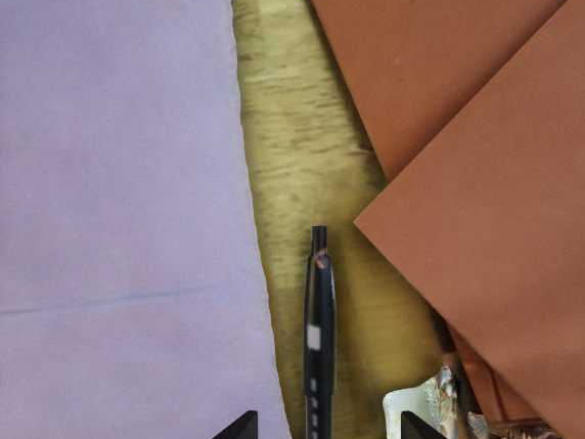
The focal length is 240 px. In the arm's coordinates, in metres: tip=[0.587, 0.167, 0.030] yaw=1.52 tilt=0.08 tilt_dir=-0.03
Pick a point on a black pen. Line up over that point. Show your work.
Black pen: pixel (314, 351)
Going straight down, the gripper lands at: (328, 385)
Gap right in the picture ≈ -0.005 m
Gap up in the picture ≈ 0.014 m
Picture right, in the arm's axes = (cos(yaw), sin(yaw)) = (cos(1.52), sin(1.52)) = (0.051, 0.999)
Picture up, in the arm's axes = (-sin(yaw), cos(yaw)) = (-0.999, 0.051)
Move = gap right × picture right + gap up × picture up = -0.005 × (0.051, 0.999) + 0.014 × (-0.999, 0.051) = (-0.014, -0.004) m
Goal = tip + move = (0.587, 0.167) + (-0.014, -0.004) = (0.573, 0.163) m
Length of the move = √((-0.014)² + (-0.004)²) = 0.015 m
Already lined up (within 0.02 m)? 0.015 < 0.02, so yes
